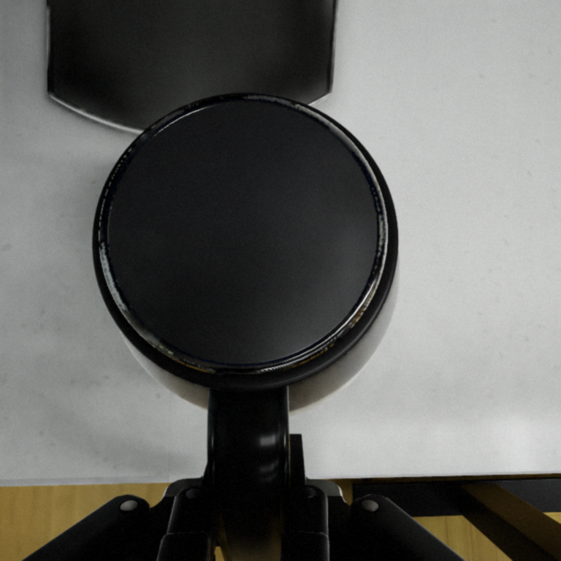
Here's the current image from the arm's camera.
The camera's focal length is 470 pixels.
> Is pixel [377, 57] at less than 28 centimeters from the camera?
No
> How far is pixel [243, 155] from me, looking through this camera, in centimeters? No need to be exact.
13
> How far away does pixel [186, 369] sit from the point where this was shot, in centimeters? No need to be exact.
13
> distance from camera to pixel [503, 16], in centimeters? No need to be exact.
36
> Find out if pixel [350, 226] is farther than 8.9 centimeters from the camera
Yes
